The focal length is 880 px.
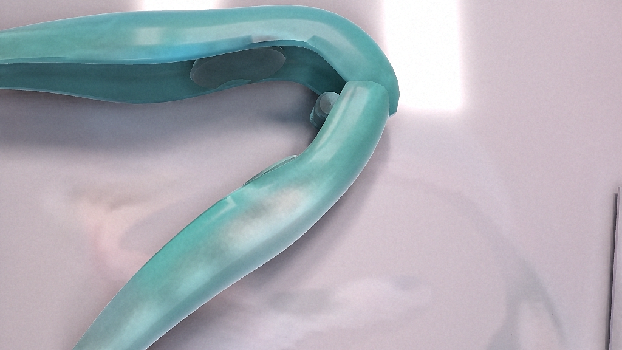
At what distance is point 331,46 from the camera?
0.883 feet

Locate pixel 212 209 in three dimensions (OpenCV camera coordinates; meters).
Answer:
(-0.027, 0.010, 0.244)

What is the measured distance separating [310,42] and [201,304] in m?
0.09

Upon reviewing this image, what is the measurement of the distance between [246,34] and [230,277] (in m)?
0.07

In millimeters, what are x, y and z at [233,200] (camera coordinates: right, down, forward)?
(-22, 7, 245)

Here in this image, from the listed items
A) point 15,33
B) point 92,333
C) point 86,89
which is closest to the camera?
point 92,333

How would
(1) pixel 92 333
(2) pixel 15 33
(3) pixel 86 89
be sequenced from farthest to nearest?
(3) pixel 86 89 > (2) pixel 15 33 > (1) pixel 92 333

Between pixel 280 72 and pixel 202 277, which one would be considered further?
pixel 280 72

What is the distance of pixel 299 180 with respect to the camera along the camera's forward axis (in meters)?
0.25

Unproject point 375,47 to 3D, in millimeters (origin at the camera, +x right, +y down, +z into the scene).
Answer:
(20, -40, 275)

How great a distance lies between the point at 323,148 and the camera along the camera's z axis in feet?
0.85

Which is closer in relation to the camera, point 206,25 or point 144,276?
point 144,276

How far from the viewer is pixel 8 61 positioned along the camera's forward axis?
0.824ft

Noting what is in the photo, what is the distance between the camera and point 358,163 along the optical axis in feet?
0.87

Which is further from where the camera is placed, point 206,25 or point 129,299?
point 206,25

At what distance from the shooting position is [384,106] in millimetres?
271

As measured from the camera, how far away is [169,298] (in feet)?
0.78

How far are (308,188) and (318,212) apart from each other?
0.01m

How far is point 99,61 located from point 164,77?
0.04 m

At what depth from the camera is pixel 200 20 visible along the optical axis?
26.1cm

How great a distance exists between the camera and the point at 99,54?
252mm
